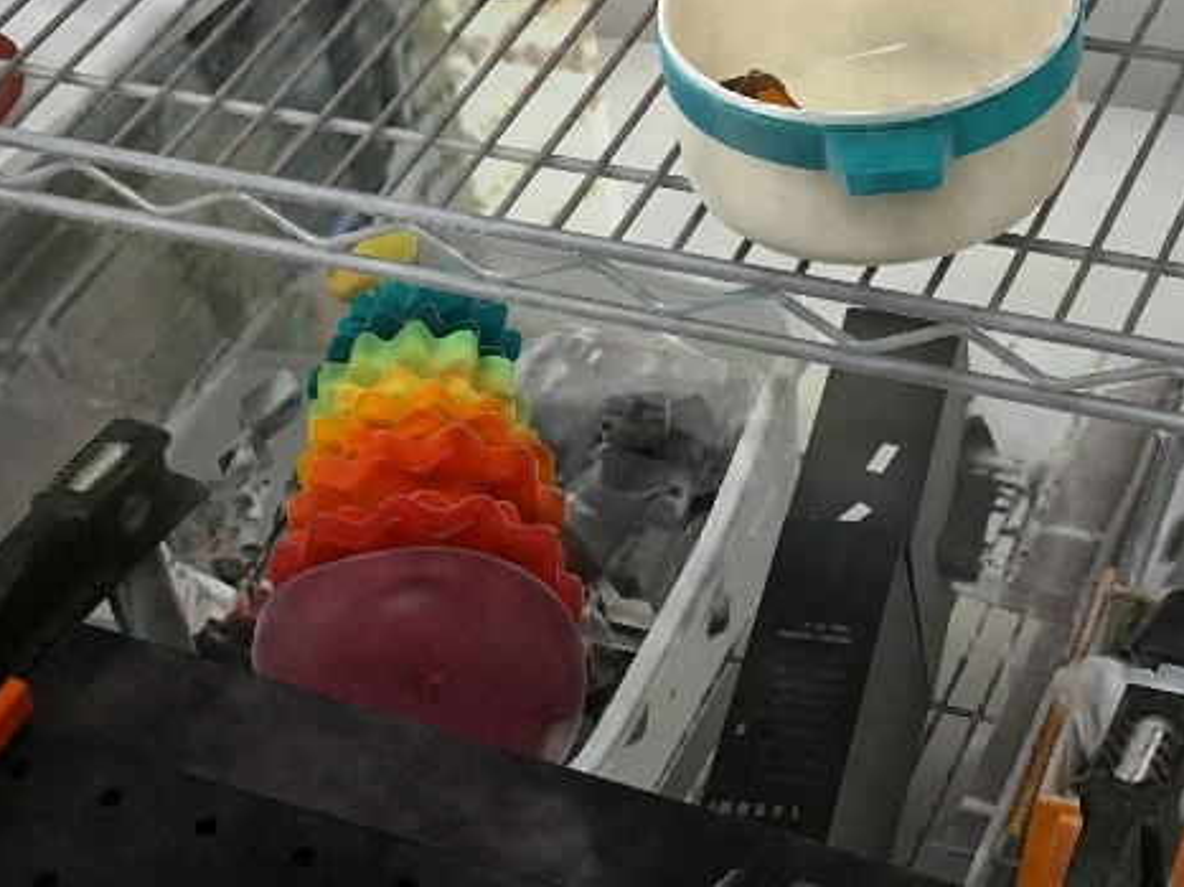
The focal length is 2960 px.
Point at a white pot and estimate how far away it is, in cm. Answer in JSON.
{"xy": [921, 39], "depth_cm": 94.3}
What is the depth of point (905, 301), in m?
0.845
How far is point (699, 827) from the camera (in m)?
0.654
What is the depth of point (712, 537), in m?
1.447
